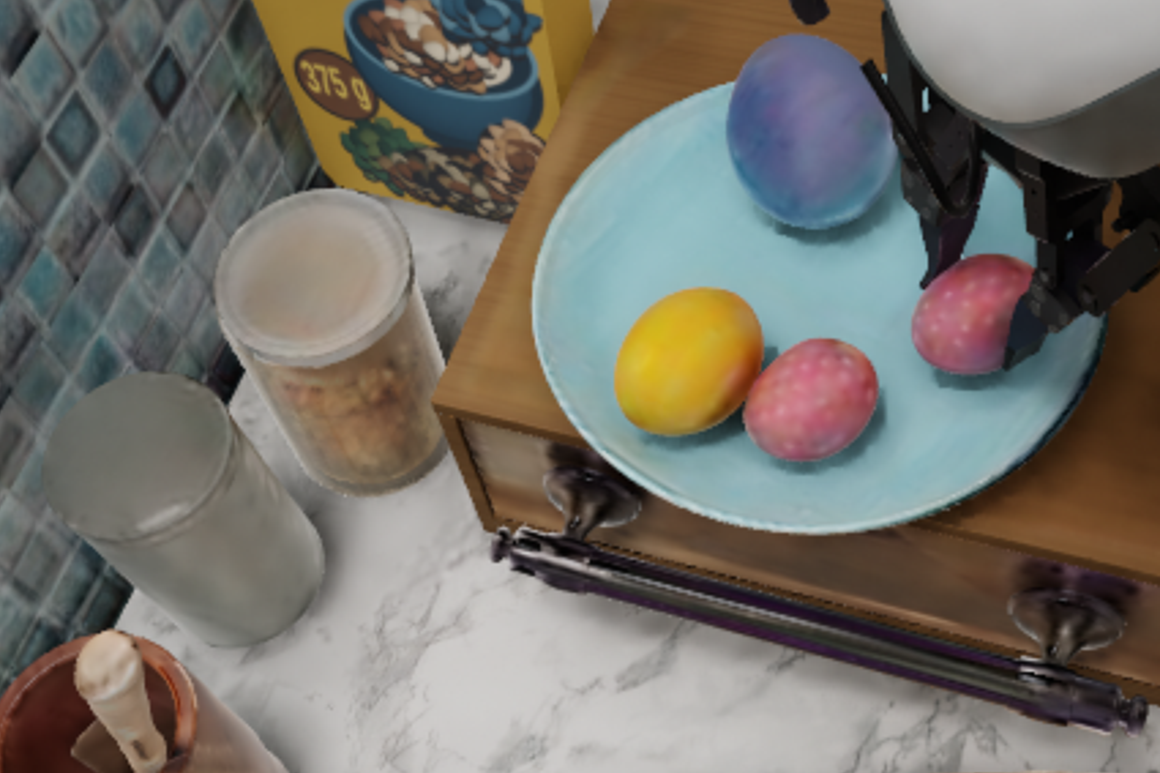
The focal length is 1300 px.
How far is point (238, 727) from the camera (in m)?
0.59
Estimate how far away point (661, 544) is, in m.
0.67
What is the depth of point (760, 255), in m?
0.62
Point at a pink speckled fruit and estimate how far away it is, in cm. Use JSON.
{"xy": [959, 345], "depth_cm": 54.9}
